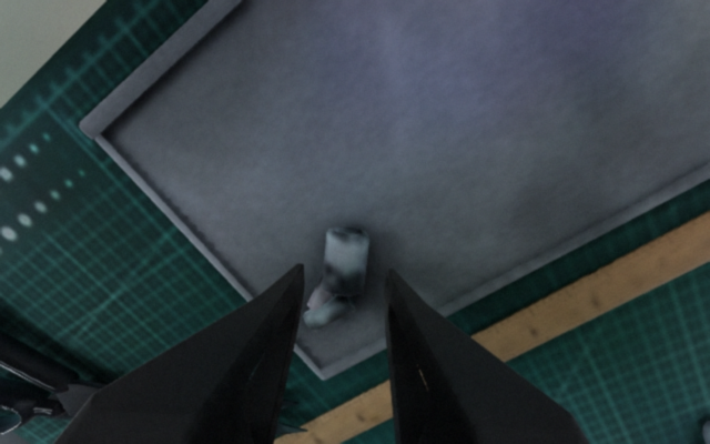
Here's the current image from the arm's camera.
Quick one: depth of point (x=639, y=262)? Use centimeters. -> 12.8 centimeters, roughly.
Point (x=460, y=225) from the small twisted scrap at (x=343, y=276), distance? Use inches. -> Around 2.4 inches.
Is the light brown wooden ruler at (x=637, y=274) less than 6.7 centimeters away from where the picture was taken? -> No.
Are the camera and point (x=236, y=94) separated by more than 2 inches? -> Yes.
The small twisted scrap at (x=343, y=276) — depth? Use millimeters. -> Estimated at 114 millimeters.
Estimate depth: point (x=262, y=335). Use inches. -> 2.6 inches or so.
